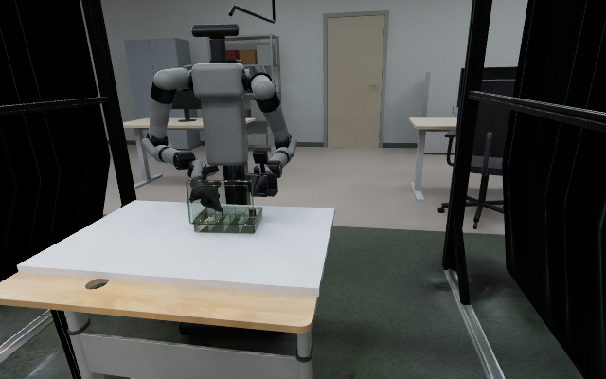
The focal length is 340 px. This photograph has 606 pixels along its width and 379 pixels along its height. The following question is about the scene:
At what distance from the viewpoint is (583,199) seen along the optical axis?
46.97 inches

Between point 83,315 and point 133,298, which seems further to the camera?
point 83,315

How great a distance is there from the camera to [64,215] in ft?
6.915

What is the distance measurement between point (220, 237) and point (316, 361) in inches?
30.73

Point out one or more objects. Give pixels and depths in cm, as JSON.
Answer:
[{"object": "green organizer box", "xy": [219, 204], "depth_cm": 101.5}]

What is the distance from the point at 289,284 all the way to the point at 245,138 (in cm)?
83.2

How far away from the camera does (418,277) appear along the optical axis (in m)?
2.042

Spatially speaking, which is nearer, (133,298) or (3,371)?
(133,298)

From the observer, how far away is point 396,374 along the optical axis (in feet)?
4.520

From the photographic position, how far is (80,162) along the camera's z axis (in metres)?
2.059

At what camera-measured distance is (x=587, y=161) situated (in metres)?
1.168

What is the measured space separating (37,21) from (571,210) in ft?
8.490

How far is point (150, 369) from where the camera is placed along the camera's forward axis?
103.5 cm

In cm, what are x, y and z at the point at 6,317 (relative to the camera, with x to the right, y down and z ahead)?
(-153.2, 66.2, 176.8)

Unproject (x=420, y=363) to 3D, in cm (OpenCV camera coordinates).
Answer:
(49.2, 72.5, 143.0)

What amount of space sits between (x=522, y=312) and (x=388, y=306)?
25.90 inches

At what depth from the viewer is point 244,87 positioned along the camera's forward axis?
1360 millimetres

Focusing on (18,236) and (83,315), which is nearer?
(83,315)
